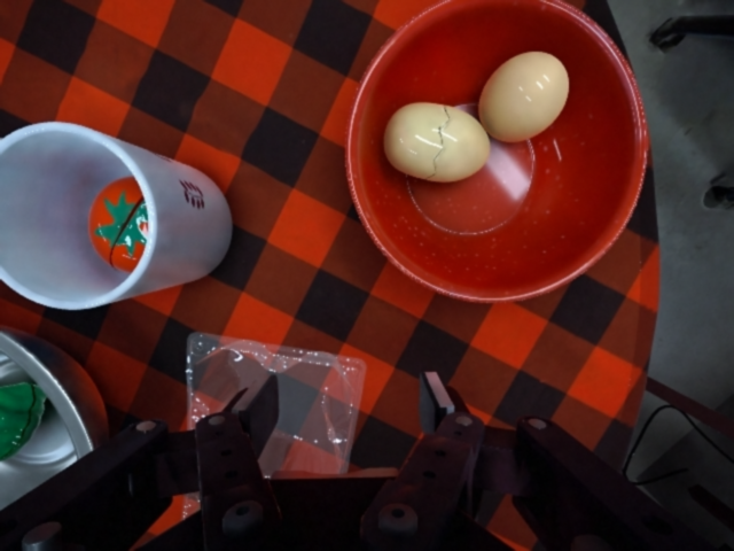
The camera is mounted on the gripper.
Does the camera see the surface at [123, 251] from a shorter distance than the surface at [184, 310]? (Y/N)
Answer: Y
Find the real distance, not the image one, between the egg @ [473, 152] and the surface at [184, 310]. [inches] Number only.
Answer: 8.7
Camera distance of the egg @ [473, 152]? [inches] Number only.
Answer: 8.4
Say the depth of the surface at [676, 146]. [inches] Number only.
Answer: 38.0
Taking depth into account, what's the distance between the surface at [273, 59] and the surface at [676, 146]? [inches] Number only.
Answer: 44.9
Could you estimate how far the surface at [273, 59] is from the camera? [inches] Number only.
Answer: 9.7
